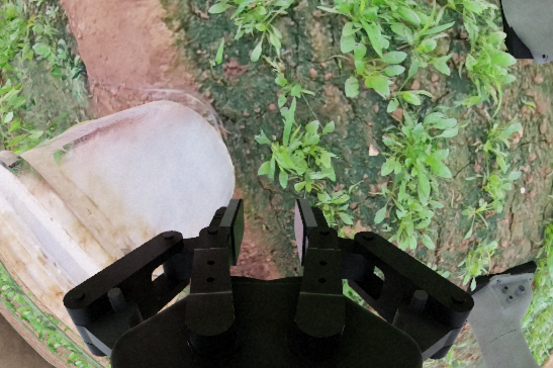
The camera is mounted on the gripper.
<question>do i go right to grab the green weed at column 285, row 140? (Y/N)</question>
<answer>Y</answer>
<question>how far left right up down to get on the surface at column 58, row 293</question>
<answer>left 30.3 centimeters and down 17.9 centimeters</answer>
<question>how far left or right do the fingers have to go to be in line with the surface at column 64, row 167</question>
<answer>left 16.6 centimeters</answer>
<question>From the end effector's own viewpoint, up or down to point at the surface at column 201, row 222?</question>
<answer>down</answer>
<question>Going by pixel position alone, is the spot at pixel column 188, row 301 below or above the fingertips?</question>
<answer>below</answer>
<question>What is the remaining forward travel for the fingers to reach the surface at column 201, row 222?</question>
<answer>about 12.2 centimeters</answer>
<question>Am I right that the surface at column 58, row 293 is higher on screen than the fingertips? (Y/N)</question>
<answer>N</answer>
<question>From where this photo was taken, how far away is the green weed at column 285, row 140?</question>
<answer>about 34.9 centimeters</answer>
